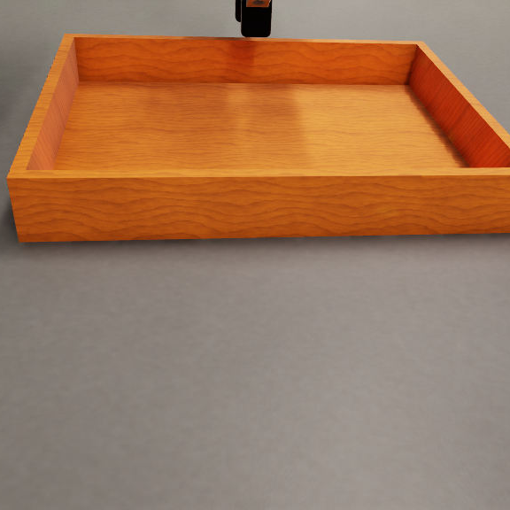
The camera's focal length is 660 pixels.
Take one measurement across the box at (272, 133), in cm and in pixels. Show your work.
Physical size ≈ 28.8 cm
Endpoints: (22, 138), (504, 129)
Size in pixels = √((504 - 22)² + (138 - 129)²) = 482 px
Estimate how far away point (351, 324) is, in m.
0.32
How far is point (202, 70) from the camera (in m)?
0.53
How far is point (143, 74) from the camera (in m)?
0.53
